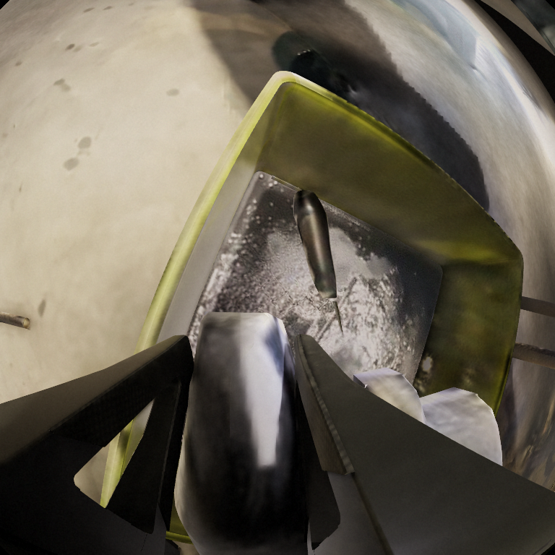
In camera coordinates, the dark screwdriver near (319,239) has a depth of 30 centimetres.
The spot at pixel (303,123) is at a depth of 21 centimetres.
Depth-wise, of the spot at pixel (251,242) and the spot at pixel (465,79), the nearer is the spot at pixel (251,242).
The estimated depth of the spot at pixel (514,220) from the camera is 50 centimetres.
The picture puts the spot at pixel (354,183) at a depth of 27 centimetres.
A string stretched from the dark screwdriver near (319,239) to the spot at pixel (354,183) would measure 8 centimetres.
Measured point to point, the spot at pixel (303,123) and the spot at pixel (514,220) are 68 centimetres apart.
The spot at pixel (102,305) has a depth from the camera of 26 centimetres.
